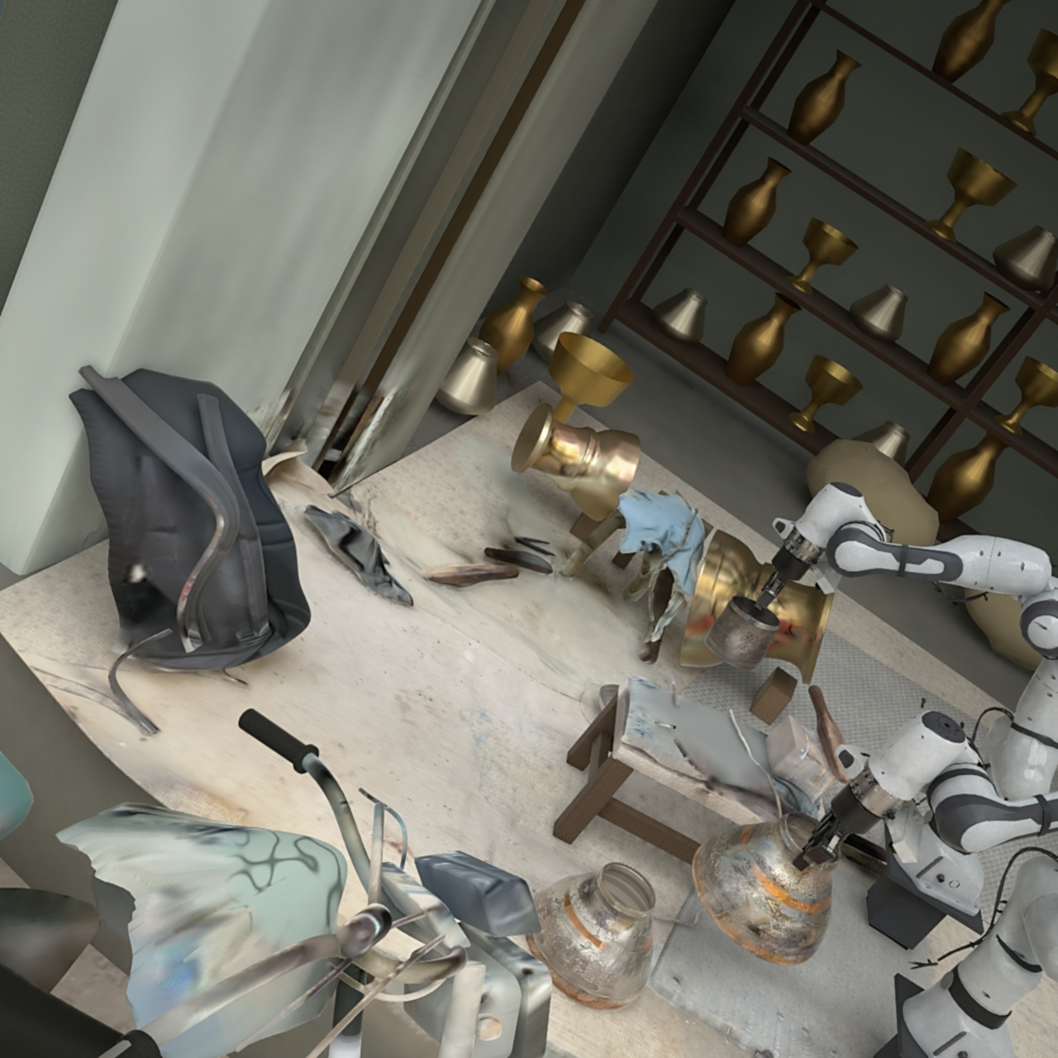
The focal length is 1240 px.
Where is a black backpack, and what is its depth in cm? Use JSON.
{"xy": [245, 590], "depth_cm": 224.8}
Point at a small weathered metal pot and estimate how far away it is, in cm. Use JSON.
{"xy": [598, 966], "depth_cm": 214.1}
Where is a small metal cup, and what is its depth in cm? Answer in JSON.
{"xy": [743, 640], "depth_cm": 263.0}
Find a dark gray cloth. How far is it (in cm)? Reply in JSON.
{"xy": [344, 530], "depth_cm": 287.0}
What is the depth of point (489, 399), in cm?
388.1
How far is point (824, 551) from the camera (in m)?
2.62
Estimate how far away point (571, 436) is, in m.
3.46
